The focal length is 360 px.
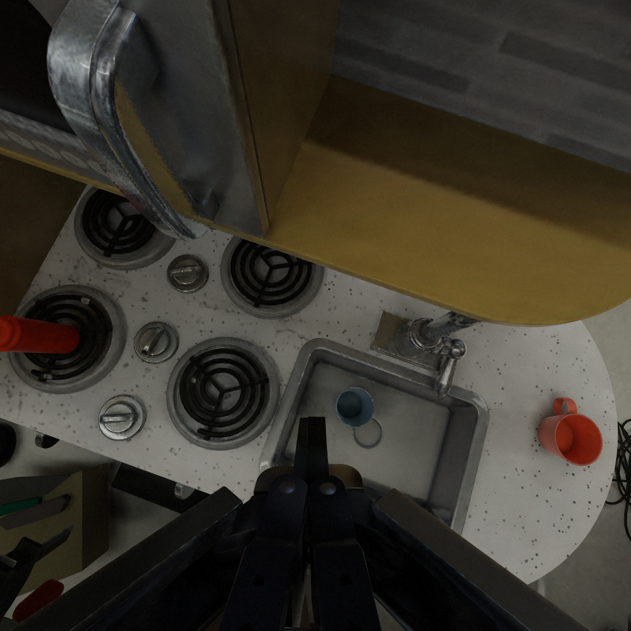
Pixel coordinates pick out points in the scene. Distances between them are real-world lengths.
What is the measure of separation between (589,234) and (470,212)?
3.14 inches

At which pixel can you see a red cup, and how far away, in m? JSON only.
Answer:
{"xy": [581, 446], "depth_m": 0.427}

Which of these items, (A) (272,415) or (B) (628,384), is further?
(B) (628,384)

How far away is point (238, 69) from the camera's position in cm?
11.3

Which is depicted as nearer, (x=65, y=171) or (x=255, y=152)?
(x=255, y=152)

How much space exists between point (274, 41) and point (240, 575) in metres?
0.169

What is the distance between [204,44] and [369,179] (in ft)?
0.496

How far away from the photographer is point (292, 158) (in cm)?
22.5

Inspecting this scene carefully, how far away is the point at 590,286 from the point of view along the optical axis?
0.224 meters

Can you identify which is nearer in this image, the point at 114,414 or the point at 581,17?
the point at 581,17

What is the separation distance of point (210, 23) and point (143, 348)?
0.397 metres

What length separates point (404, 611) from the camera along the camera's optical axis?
9.3 cm

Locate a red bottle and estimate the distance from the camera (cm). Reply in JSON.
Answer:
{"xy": [23, 340], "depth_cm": 35.1}

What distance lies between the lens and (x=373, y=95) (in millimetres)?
248

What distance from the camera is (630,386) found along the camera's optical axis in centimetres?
103.2

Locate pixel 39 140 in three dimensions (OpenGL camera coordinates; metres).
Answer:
(-0.151, 0.096, -0.198)

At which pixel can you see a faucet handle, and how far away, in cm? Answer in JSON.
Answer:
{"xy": [454, 348], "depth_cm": 41.0}

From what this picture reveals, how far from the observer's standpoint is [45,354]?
0.425 m

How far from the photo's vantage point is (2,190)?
383 mm

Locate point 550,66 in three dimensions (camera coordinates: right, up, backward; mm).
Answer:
(133, 141, -199)

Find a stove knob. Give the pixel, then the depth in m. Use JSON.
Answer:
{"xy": [189, 272], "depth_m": 0.453}
